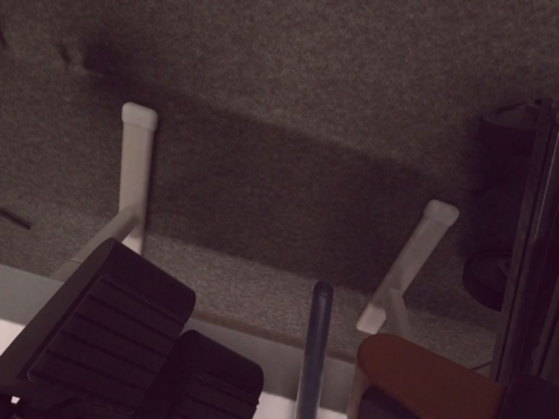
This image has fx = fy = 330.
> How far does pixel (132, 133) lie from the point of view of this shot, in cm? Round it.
Looks like 71 cm.
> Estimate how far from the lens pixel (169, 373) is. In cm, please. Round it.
8 cm from the camera.
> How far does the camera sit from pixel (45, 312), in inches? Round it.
Depth: 3 in.
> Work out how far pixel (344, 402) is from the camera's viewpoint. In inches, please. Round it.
I'd estimate 4 in.
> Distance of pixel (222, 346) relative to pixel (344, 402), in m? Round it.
I'd say 0.05 m.
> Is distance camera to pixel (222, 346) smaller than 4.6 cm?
No
